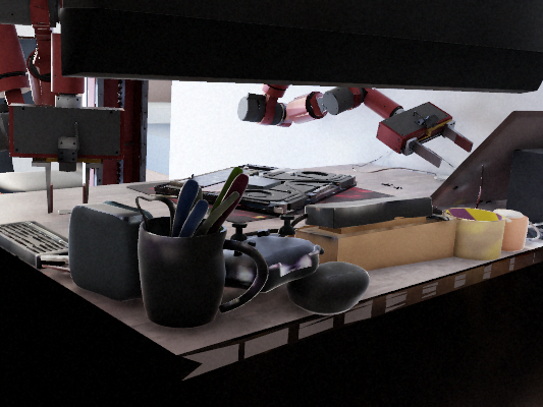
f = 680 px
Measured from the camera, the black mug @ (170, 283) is sixty centimetres away.
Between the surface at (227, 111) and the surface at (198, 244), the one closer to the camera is the surface at (198, 244).
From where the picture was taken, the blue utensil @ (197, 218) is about fifty-nine centimetres away.
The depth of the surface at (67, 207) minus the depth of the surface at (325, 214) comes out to twenty-four centimetres.
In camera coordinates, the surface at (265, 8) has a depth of seventy-six centimetres.
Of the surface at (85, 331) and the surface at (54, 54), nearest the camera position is the surface at (85, 331).
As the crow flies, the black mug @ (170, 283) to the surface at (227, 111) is one hundred fifty-eight centimetres.
